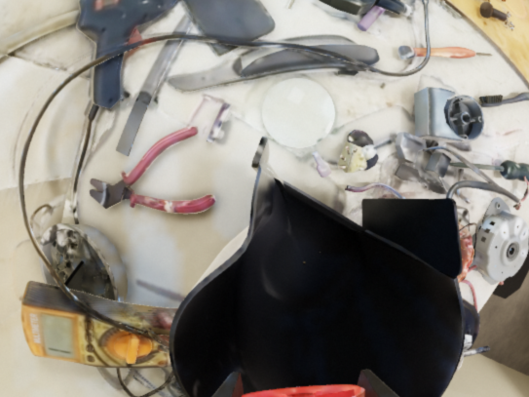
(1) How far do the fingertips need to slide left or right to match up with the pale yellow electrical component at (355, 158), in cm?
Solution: 4.8 to the right
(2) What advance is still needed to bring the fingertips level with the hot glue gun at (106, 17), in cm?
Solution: 10.6
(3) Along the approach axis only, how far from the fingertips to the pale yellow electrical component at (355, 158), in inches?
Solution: 5.3
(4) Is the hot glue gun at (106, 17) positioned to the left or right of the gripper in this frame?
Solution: left
